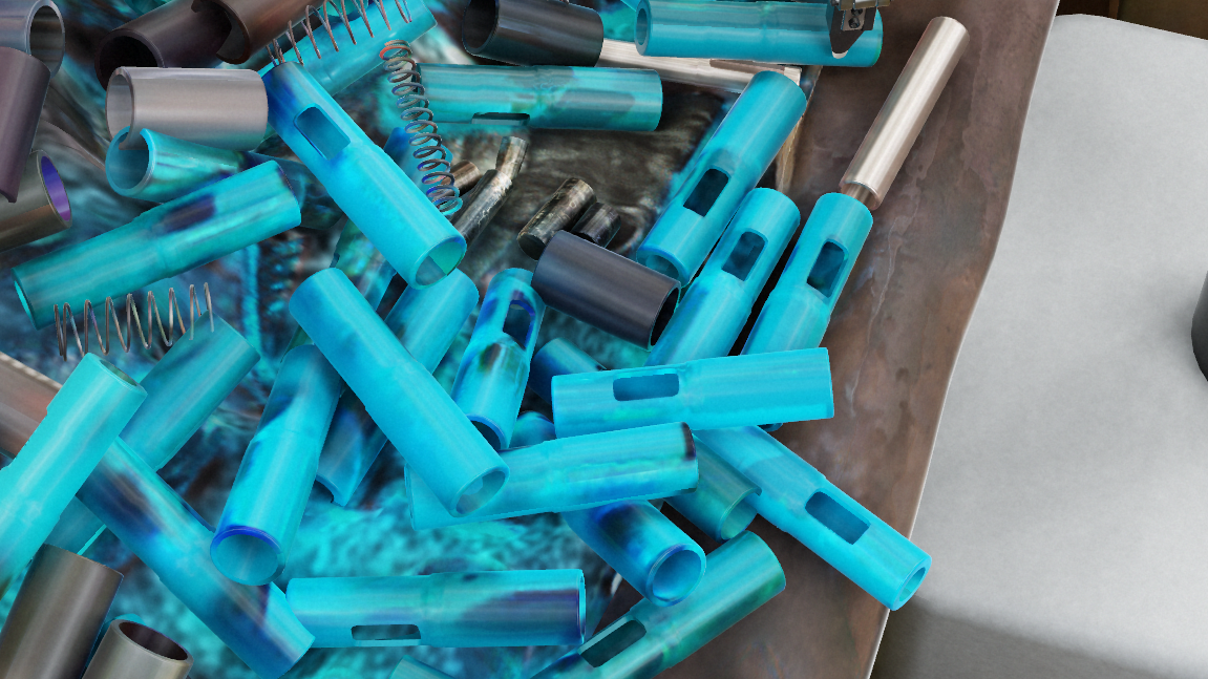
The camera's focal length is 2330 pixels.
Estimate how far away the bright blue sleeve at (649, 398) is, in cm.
97.4
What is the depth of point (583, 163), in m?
1.092
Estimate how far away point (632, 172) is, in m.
1.091
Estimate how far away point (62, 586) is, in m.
0.873
